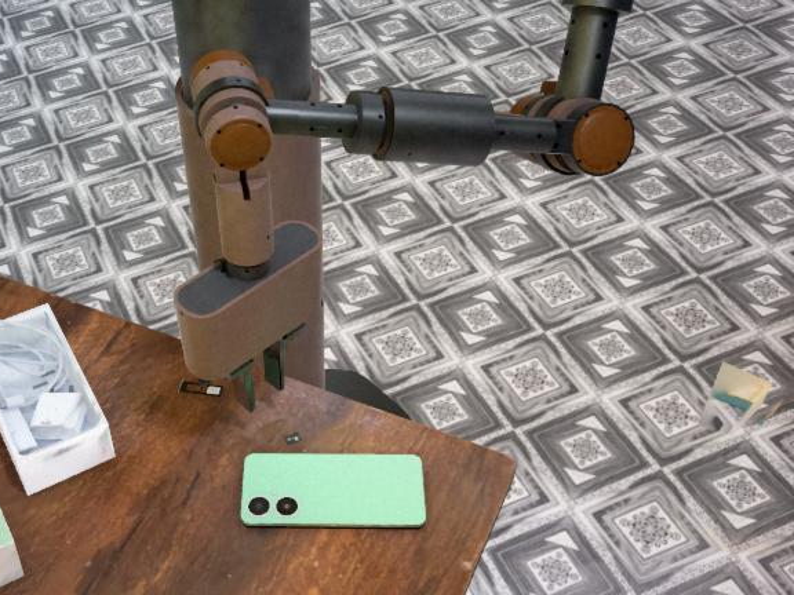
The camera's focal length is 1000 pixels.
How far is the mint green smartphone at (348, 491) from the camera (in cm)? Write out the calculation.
Actual size: about 16.8 cm
Opposite edges: (241, 490), (424, 492)
Size in pixels = sqrt((424 - 241)^2 + (492 - 490)^2) = 183 px
Depth = focal length * actual size / size in pixels = 1000 * 16.8 / 183 = 91.8 cm
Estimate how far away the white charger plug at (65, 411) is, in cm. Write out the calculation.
Actual size: about 4.8 cm
Opposite edges: (34, 411), (85, 411)
Size in pixels = 85 - 34 = 51 px
Depth = focal length * actual size / size in pixels = 1000 * 4.8 / 51 = 94.1 cm
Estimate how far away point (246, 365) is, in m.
0.89
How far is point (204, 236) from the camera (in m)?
1.31
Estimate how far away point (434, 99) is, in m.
0.80
